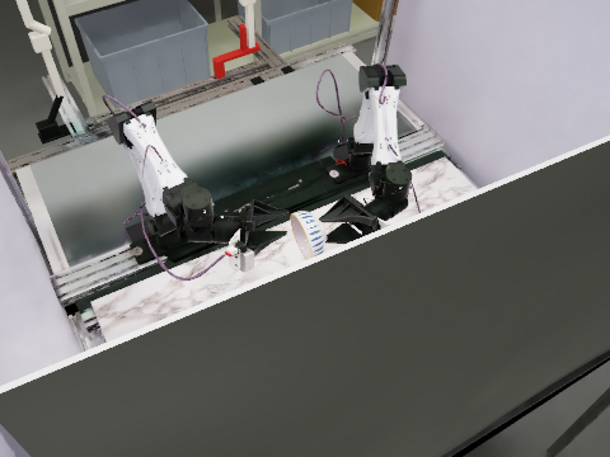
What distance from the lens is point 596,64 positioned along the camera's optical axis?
133.4cm

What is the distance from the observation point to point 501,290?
698 mm

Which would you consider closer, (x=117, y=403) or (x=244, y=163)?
(x=117, y=403)

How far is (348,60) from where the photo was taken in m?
2.150

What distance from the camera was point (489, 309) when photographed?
2.387 ft

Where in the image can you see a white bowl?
(306, 230)

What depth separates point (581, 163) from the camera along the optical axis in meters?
0.554

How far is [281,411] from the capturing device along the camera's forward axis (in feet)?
2.085

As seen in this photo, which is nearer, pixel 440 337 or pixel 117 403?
pixel 117 403

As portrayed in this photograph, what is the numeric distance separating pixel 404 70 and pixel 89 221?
107.8 cm

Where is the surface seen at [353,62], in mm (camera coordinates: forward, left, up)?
(2141, -173, 588)

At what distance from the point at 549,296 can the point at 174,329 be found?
569 mm

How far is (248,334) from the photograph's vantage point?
18.97 inches

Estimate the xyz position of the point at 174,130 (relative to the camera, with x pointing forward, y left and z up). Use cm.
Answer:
(189.6, 41.3, 31.2)

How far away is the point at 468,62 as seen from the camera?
167.9cm

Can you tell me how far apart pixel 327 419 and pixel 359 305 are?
0.245 meters

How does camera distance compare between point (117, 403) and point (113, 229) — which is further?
point (113, 229)

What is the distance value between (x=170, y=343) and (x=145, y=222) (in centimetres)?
126.5
